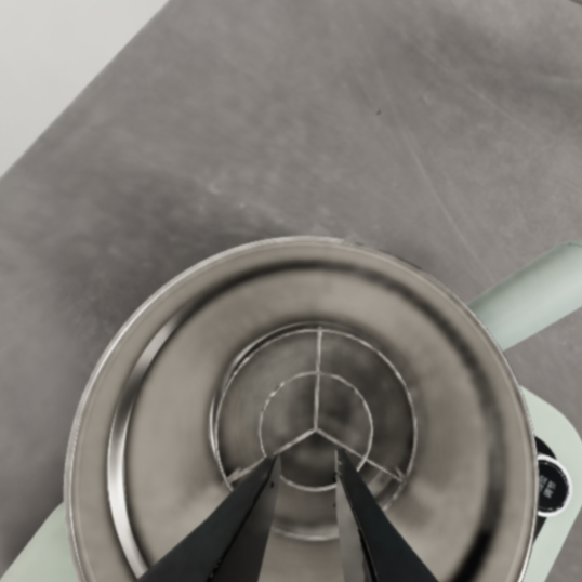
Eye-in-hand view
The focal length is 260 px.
Q1. What is the true 3D distance from the spot at (25, 291) to the spot at (508, 105)?
A1. 521mm

Q2. What is the true 3D distance from the spot at (516, 473) to the spot at (513, 359)?
A2. 175mm

Q3. What is the true 3D distance from the spot at (109, 392) to the spot at (32, 140)?
A3. 376mm

